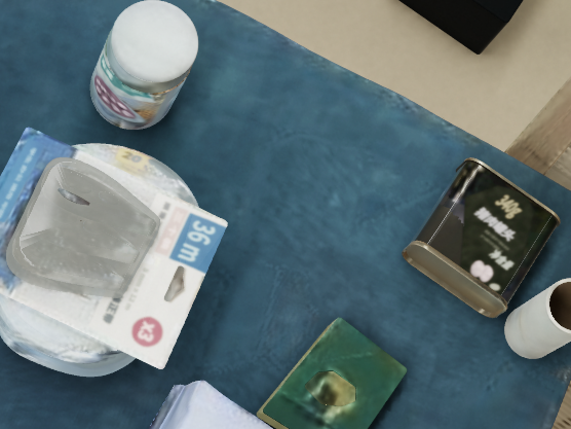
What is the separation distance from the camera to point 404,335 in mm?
1500

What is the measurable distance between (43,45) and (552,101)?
42.2 cm

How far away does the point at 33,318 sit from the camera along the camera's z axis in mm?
1319

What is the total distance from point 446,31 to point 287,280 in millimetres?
983

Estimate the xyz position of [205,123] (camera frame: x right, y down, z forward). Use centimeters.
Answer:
(-6.6, -7.5, 151.3)

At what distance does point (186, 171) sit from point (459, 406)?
29.5 centimetres

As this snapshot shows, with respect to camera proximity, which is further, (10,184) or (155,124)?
(155,124)

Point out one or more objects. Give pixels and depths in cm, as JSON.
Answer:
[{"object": "black container", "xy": [471, 217], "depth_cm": 148.6}, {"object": "white cardboard roll", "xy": [556, 304], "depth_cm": 149.9}]

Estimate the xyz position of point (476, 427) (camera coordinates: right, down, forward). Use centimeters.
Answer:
(15.5, 17.3, 149.2)

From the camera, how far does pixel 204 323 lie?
1467mm

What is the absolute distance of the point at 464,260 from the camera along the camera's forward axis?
4.838ft

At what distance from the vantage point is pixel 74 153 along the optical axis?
4.428 feet

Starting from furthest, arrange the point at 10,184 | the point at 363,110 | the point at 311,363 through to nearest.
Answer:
the point at 363,110 > the point at 311,363 > the point at 10,184

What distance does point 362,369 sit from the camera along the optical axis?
1.46 metres

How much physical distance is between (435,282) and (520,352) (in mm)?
89

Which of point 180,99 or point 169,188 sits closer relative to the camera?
point 169,188

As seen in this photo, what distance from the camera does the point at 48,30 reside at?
1.51 metres

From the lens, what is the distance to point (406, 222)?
1527 mm
